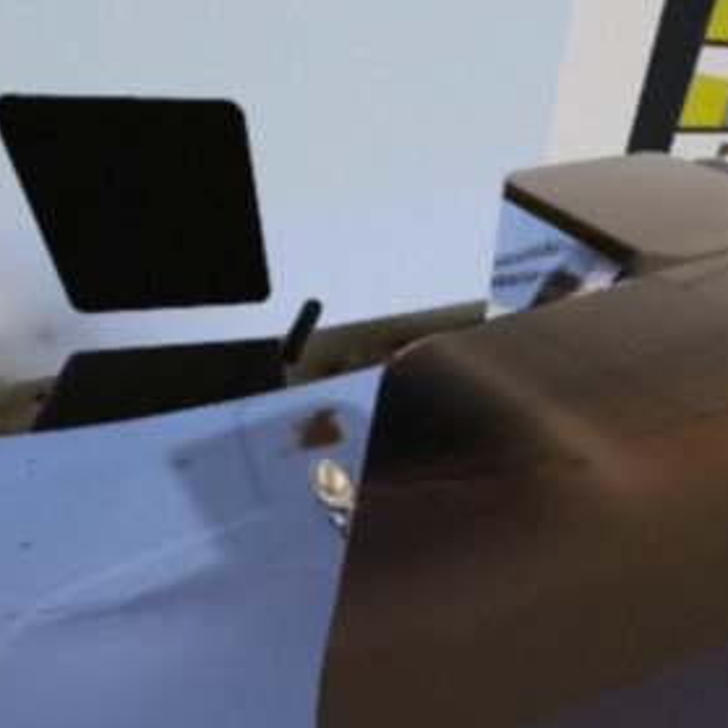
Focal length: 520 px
1. How far does the camera sit from pixel (486, 653)? In centimeters, please.
Maybe 6.5 centimetres.
2. Where along the depth axis is pixel (713, 664), counting from the camera? In centimeters, please.
It's 6.6 centimetres away.
3. I need the actual distance from pixel (530, 283) to pixel (533, 598), not the on-screen one. In centimeters, please.
My estimate is 20.8 centimetres.
